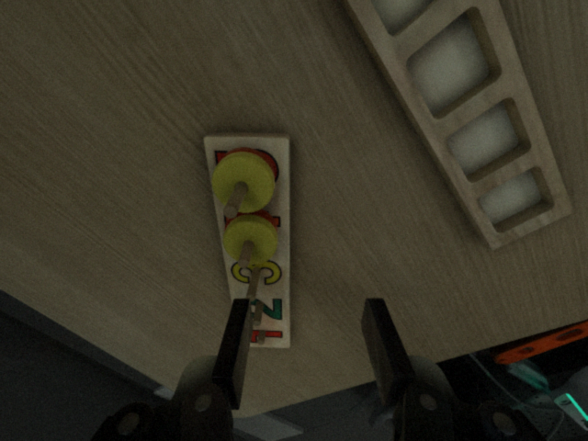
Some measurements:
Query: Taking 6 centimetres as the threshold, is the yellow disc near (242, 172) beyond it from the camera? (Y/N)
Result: Y.
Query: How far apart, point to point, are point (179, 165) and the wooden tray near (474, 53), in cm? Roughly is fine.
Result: ~19 centimetres.
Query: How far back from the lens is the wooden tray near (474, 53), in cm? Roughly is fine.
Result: ~14 centimetres.
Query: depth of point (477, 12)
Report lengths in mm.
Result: ~124 millimetres.
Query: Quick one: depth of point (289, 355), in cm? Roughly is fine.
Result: ~30 centimetres.
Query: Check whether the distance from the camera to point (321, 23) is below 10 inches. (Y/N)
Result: Y.
